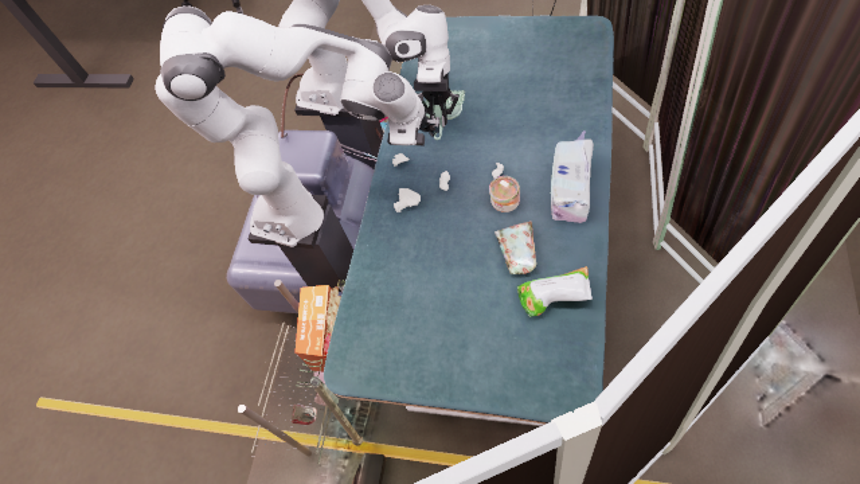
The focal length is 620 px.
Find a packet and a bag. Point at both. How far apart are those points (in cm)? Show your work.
Packet: at (520, 258), depth ≈ 166.4 cm
Bag: at (532, 295), depth ≈ 160.1 cm
Gap in the image plane ≈ 9.4 cm
Depth gap = 166.4 − 160.1 = 6.3 cm
Distance = √(gap in the image plane² + depth gap²) = √(9.4² + 6.3²) = 11.3 cm
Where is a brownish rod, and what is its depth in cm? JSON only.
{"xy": [332, 402], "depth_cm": 188.2}
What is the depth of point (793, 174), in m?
1.563
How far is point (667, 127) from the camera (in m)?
2.264
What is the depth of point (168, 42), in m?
1.248
